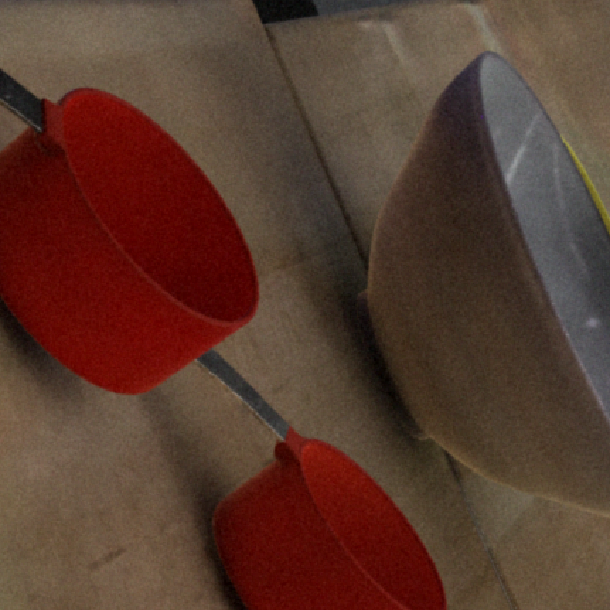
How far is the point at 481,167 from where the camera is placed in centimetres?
123.8

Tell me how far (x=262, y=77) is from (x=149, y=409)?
0.317 meters

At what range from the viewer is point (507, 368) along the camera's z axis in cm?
123.6

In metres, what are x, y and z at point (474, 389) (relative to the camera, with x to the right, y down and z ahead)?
(0.056, 0.028, 1.252)

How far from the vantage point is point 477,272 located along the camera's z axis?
48.58 inches

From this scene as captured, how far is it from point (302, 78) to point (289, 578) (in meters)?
0.404

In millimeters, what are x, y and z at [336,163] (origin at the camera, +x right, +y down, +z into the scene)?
(11, -52, 1379)

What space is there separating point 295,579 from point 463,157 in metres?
0.272

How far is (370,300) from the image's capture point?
1297 mm

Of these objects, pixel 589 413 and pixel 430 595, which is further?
pixel 589 413

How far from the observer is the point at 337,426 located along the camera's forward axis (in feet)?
3.987

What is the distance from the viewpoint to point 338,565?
3.299 ft

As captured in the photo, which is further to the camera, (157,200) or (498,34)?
(498,34)

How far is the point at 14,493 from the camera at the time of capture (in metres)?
0.888

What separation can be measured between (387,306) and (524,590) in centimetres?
16.3

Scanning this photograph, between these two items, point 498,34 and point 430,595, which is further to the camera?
point 498,34

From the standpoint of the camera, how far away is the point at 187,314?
3.027 ft
